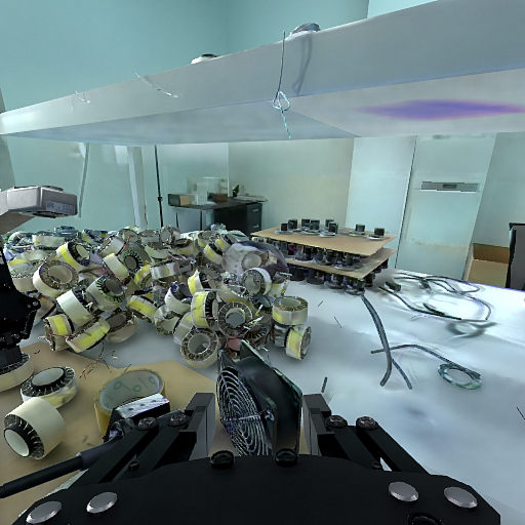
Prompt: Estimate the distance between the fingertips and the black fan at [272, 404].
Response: 175mm

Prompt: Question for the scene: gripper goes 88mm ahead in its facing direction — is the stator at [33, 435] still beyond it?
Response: yes

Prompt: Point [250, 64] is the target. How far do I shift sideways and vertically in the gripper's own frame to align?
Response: 12mm to the left; 312mm up

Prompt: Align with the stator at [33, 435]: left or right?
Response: left

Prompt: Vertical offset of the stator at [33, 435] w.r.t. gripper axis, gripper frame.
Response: 119mm down

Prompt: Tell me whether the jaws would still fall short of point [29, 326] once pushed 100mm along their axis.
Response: yes

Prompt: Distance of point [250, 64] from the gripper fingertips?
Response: 366mm

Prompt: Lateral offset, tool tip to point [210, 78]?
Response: 66mm to the left

